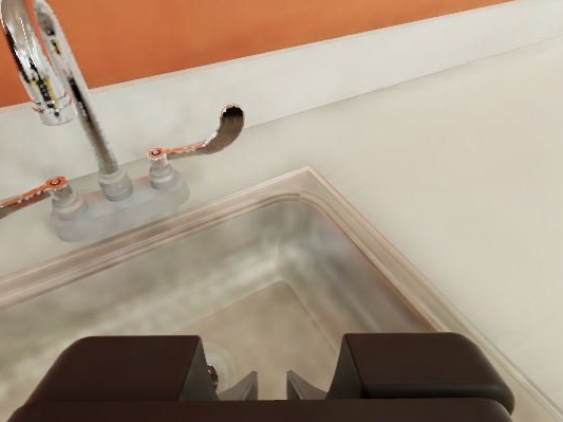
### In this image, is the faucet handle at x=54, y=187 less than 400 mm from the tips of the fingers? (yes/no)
Yes

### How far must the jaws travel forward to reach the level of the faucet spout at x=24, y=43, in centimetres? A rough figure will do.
10 cm

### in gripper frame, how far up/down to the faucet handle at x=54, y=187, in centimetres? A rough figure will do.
Up 2 cm

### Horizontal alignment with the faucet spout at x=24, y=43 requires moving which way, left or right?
Left

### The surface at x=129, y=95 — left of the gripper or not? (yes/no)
Yes

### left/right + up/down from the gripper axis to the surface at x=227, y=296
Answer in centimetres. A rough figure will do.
Left 6 cm; down 15 cm

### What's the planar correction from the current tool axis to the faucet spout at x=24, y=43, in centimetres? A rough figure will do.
Left 14 cm; up 14 cm

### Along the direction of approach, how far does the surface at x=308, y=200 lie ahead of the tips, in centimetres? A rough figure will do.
28 cm

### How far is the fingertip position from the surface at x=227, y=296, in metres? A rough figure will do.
0.30 m

